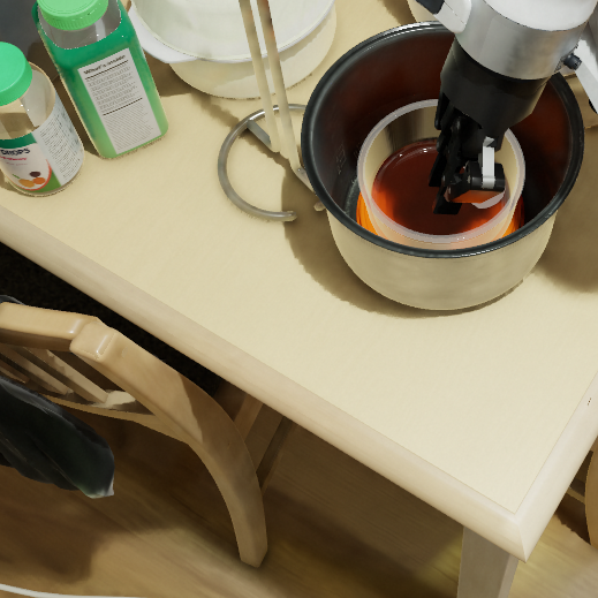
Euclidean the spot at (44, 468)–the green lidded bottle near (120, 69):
15.9 inches
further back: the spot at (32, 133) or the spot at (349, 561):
the spot at (349, 561)
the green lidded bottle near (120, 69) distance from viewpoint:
39.9 inches
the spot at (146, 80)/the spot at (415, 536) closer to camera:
the spot at (146, 80)
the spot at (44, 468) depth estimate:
44.7 inches
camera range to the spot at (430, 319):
39.8 inches
